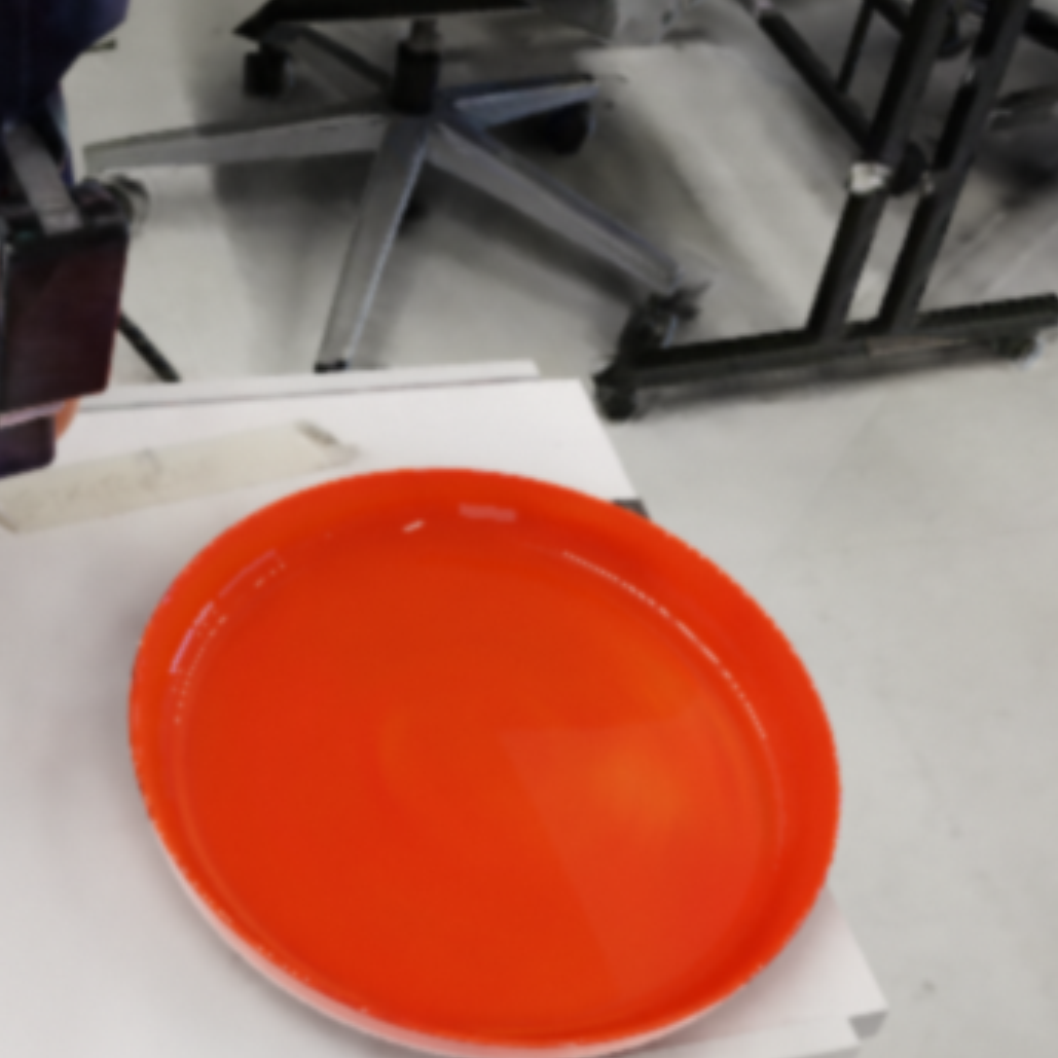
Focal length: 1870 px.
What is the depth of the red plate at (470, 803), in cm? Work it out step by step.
Real size ≈ 18.2 cm
Edges: (133, 766), (838, 766)
Apparent size = 838 - 133 = 705 px
Distance from the camera = focal length × real size / apparent size = 1870 × 18.2 / 705 = 48.3 cm
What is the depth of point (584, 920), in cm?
45.5
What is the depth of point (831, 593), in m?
1.75
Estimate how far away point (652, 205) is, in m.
2.24
